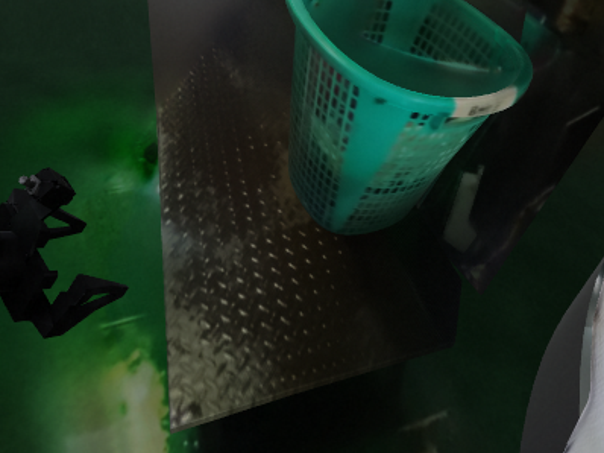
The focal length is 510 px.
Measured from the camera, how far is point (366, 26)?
1121 mm

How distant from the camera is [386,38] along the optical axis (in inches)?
45.74

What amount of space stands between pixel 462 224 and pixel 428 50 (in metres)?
0.383

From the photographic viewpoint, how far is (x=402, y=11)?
3.483 ft

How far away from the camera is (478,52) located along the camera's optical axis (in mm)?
878

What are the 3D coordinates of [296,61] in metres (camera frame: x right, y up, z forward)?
(-0.006, 0.281, 0.853)

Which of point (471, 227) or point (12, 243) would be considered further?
point (471, 227)

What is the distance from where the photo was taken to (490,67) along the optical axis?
0.833m

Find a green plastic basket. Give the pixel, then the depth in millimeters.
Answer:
(408, 78), 1199 millimeters

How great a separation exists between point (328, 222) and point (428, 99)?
48.0 centimetres

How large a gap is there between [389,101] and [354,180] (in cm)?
24.9

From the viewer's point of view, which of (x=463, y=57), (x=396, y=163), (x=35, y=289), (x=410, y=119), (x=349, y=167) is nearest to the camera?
(x=35, y=289)

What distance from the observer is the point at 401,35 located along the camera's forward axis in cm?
112.9

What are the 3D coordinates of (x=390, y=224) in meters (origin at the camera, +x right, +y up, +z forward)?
(0.195, 0.007, 1.076)

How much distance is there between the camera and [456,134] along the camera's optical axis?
2.197 feet

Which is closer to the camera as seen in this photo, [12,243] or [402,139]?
[12,243]

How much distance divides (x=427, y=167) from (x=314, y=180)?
0.238 metres

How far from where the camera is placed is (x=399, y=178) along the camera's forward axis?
78.2 cm
